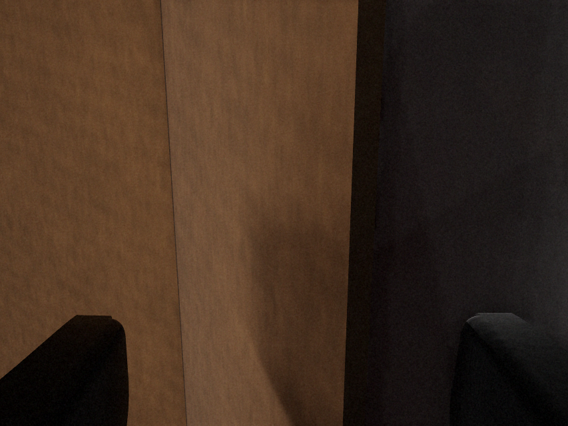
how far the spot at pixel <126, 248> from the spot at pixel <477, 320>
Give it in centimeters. 9.4
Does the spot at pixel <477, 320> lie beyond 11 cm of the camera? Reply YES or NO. NO
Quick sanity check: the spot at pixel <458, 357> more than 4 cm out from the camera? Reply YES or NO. YES
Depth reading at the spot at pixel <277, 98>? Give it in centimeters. 8.7
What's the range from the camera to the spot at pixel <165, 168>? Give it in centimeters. 14.7
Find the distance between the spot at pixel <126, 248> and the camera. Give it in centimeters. 16.4
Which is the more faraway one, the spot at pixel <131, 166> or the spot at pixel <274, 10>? spot at pixel <131, 166>
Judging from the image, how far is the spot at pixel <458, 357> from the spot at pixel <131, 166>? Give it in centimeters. 8.3
